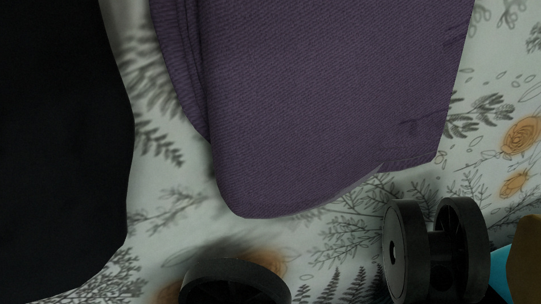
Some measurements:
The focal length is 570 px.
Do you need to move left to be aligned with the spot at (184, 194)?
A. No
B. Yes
B
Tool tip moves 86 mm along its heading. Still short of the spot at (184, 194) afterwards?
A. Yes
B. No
A
